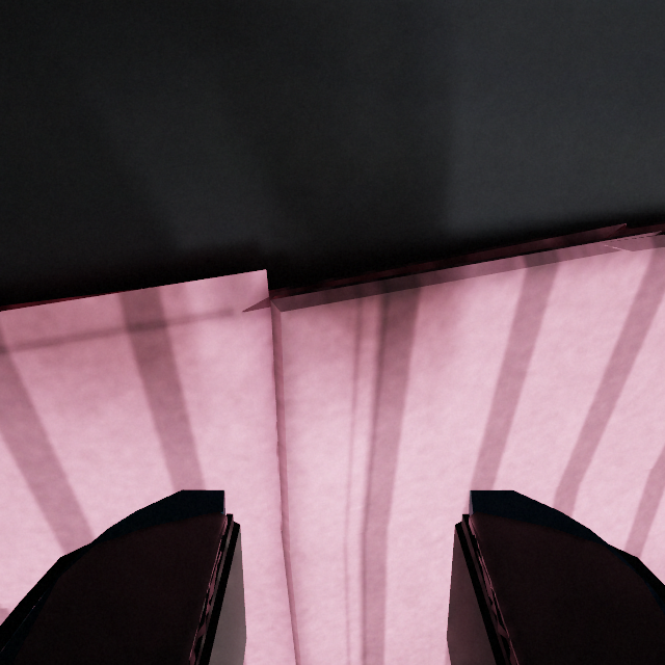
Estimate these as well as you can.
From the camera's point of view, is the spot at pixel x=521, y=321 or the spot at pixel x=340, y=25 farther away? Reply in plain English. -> Measured from the camera, the farther of the spot at pixel x=340, y=25 and the spot at pixel x=521, y=321 is the spot at pixel x=521, y=321.
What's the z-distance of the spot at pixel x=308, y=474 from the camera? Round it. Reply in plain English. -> The spot at pixel x=308, y=474 has a depth from the camera of 6 inches.
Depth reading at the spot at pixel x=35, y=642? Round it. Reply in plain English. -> The z-distance from the camera to the spot at pixel x=35, y=642 is 3 inches.
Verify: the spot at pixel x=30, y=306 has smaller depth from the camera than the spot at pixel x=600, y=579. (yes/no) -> No
